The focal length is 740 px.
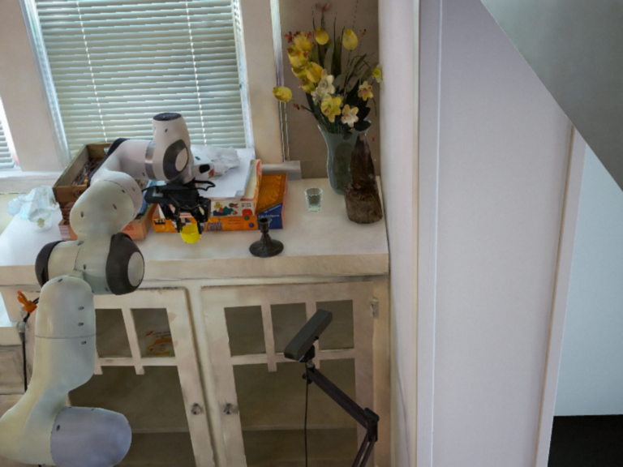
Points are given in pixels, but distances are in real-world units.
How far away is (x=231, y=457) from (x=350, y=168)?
1017 millimetres

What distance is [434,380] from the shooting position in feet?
3.34

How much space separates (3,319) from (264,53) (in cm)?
108.8

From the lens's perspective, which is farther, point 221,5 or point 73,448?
point 221,5

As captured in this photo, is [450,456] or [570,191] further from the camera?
[450,456]

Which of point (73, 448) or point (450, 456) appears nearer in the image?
point (450, 456)

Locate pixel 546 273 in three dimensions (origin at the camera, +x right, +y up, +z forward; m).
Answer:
(0.295, -0.050, 0.932)

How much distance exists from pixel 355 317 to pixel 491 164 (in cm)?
130.0

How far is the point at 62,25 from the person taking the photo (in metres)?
2.16

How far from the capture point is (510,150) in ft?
2.80

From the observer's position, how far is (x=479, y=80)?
0.81 metres

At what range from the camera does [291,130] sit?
7.558 ft

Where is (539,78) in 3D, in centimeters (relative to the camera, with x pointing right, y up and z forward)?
(11.5, 7.8, 37.3)

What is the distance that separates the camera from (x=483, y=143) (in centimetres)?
84.9

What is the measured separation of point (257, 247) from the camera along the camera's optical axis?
2.01 metres

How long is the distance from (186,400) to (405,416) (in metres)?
0.86

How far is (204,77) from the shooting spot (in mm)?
2223
